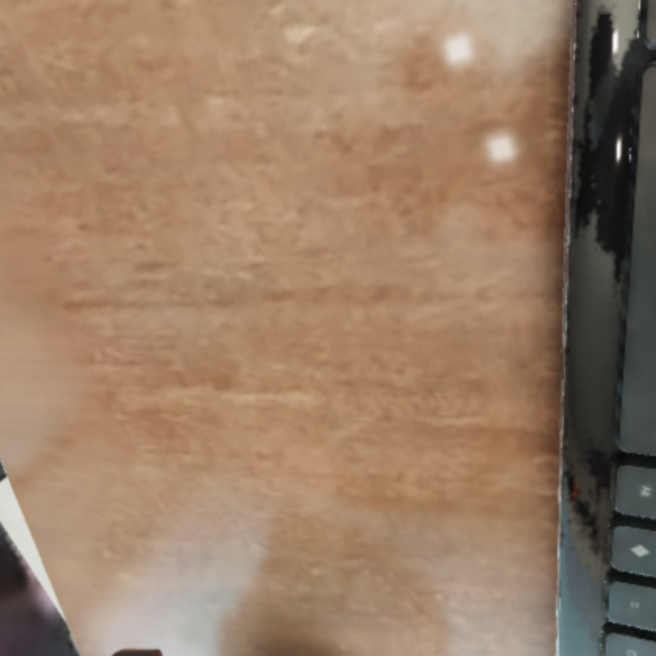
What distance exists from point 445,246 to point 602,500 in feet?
0.32

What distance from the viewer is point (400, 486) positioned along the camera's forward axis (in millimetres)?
219

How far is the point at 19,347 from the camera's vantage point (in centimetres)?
25.0

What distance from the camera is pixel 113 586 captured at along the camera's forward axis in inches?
12.27

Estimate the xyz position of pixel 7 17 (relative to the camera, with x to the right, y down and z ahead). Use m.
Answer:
(-0.098, -0.104, 0.174)

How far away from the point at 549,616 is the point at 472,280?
0.15 meters

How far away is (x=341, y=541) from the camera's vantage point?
0.804 feet

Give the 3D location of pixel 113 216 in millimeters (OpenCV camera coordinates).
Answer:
(-69, -46, 200)

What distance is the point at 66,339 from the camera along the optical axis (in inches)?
9.41

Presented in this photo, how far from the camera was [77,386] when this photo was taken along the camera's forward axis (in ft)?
0.82

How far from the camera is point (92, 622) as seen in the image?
1.090 feet

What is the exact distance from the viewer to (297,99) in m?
0.15

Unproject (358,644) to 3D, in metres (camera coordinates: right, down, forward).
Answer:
(0.023, 0.127, 0.275)

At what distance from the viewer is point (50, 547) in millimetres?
312
